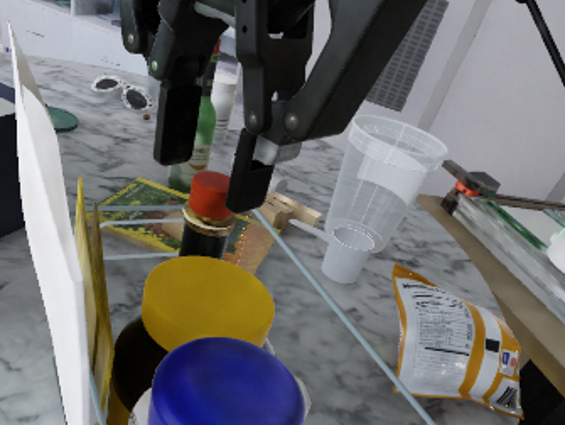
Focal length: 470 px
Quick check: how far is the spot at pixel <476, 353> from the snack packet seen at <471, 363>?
0.9cm
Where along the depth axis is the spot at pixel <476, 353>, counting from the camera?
39.0cm
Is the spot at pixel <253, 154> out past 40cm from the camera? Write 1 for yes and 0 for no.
0
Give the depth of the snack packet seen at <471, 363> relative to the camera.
38.8cm
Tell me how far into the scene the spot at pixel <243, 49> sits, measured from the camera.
18.8cm
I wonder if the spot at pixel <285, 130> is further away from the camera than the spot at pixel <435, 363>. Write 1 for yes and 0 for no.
0
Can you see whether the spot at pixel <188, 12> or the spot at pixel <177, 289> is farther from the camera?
The spot at pixel <188, 12>
